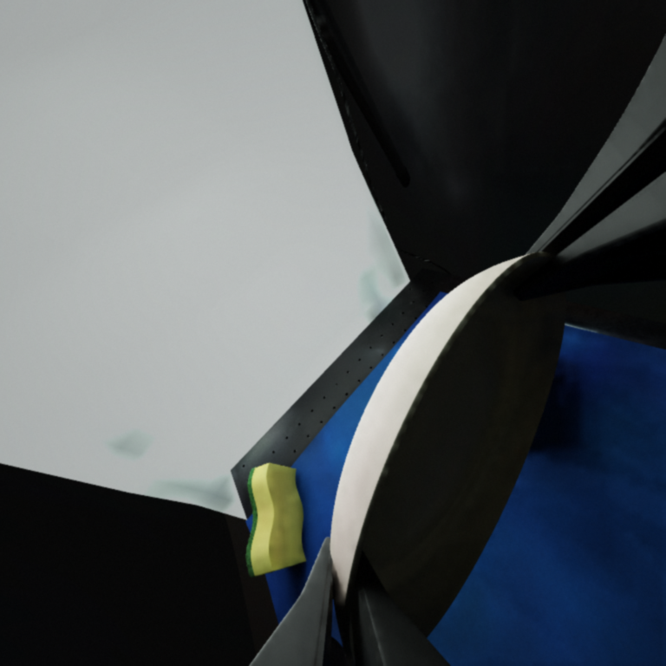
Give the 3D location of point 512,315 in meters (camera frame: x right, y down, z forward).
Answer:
(0.111, -0.011, 0.156)

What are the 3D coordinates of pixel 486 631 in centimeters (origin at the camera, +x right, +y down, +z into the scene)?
(12.6, 24.6, 20.8)

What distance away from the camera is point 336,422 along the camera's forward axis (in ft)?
1.28

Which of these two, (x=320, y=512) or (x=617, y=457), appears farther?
(x=320, y=512)

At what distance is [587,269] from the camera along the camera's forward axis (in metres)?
0.11

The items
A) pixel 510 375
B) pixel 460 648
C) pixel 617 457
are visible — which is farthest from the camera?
pixel 617 457

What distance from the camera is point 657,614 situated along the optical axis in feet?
0.59

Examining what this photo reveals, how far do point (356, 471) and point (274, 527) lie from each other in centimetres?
27.9

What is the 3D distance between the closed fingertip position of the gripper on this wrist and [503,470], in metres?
0.16

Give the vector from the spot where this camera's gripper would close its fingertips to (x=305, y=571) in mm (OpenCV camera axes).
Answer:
(-34, 194, 194)

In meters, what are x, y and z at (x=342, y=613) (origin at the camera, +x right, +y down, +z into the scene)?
(0.003, 0.076, 0.068)

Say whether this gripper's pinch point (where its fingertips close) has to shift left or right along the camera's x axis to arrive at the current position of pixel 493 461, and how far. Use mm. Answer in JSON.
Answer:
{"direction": "right", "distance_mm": 123}

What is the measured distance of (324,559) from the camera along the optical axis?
77 millimetres

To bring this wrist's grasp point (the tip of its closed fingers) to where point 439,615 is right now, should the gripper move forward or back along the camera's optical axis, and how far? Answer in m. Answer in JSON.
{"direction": "forward", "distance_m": 0.043}

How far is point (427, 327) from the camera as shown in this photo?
0.08 metres

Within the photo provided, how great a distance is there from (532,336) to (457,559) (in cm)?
15.6

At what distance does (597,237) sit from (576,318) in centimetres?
32.3

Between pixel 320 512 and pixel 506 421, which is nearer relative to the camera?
pixel 506 421

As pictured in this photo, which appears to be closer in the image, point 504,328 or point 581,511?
point 504,328

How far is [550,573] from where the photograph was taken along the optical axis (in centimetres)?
21.1

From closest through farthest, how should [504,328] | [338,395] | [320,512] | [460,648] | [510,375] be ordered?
[504,328] → [510,375] → [460,648] → [320,512] → [338,395]

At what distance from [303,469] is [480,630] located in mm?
235

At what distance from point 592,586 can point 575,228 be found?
28.0 centimetres

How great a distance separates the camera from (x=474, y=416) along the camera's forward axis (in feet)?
0.56

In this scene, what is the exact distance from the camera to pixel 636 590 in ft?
0.62

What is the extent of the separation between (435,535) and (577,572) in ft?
0.48

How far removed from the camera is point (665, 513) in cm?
20.3
